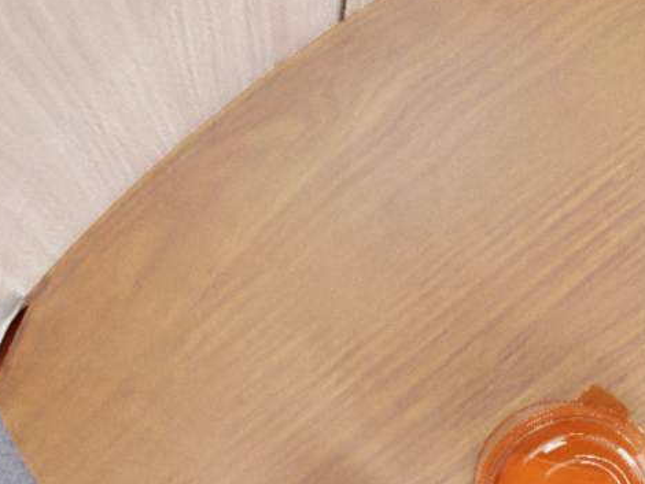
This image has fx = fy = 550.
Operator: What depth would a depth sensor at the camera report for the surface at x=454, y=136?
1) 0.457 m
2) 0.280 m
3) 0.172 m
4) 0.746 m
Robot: 2
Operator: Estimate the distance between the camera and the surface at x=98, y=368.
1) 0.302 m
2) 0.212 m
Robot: 1
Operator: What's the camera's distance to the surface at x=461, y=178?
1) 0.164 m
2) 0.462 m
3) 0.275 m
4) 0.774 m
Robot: 3
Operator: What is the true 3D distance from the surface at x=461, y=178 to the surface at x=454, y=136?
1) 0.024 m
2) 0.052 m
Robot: 1
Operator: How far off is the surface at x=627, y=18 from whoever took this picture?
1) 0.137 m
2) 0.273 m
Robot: 2
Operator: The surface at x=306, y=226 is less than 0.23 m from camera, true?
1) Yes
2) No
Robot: 2
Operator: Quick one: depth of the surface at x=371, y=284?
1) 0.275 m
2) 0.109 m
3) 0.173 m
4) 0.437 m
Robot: 1
